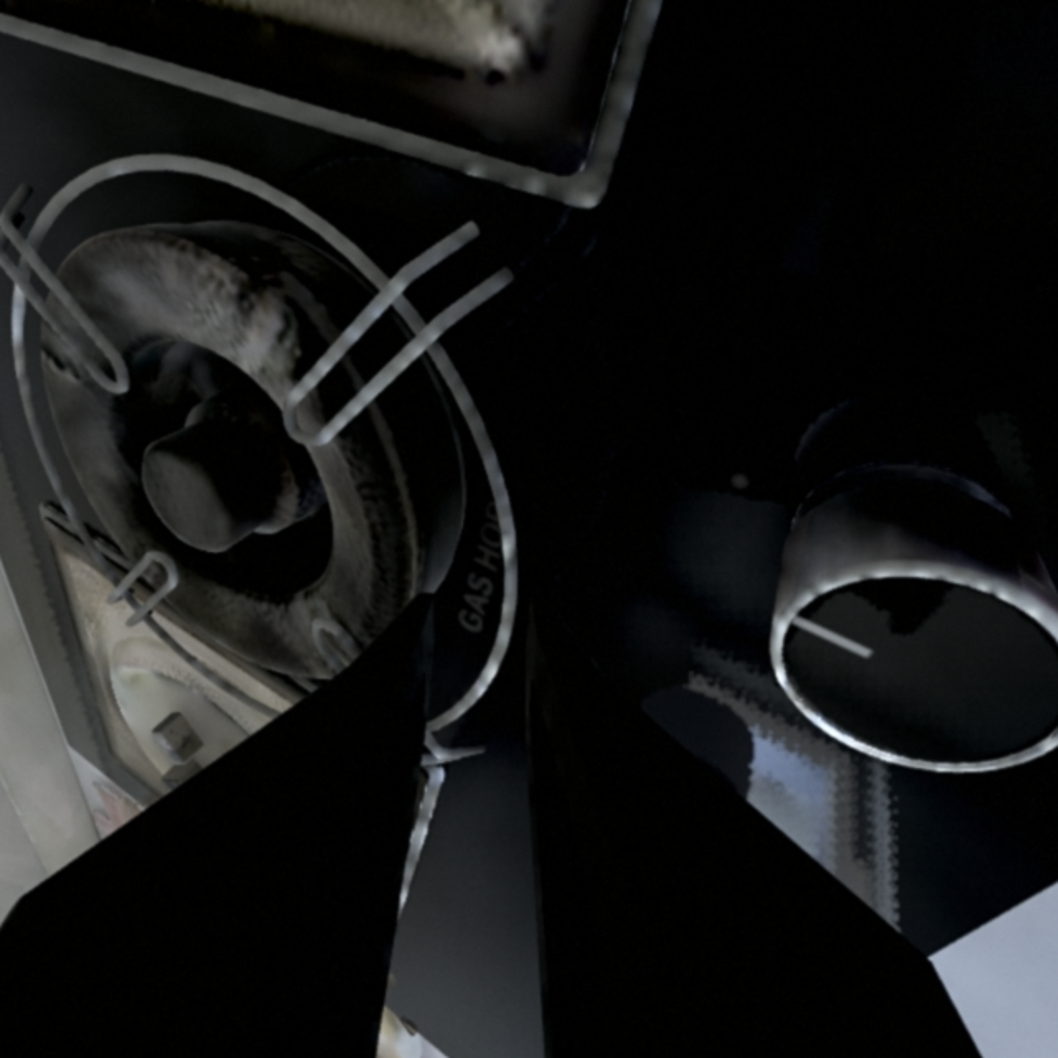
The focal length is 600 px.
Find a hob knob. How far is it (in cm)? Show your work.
Location: (902, 668)
Edges: (917, 767), (955, 488)
Apparent span = √((955 − 917)² + (767 − 488)²) = 282 px
Real span ≈ 4.3 cm
Depth = focal length × real span ÷ apparent span = 600 × 4.3 ÷ 282 = 9.1 cm
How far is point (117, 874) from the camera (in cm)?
4.3
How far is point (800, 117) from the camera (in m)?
0.092
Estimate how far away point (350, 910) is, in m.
0.082
